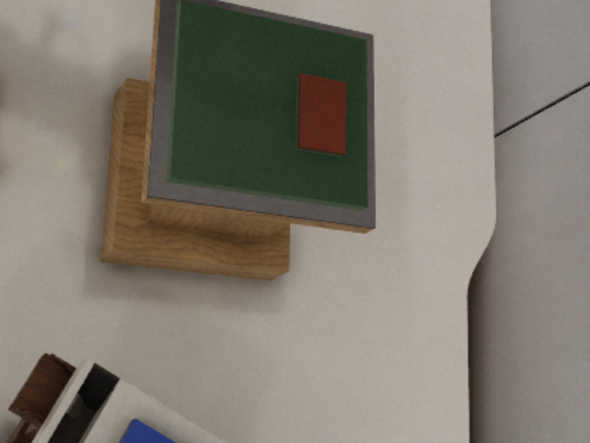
For my depth test, please say which of the square-topped stand located at column 160, row 213 and the spot at column 527, row 285 is the farther object.
=> spot at column 527, row 285
Let me know the depth of the spot at column 11, row 138. In mm, please. Digits only.
=> 621
Of the two, the spot at column 55, row 142 and the green square panel located at column 271, row 133, which is closest to the camera?
=> green square panel located at column 271, row 133
Would you say the spot at column 107, row 167 sits under 810 millimeters away from the camera? True or false?
=> True
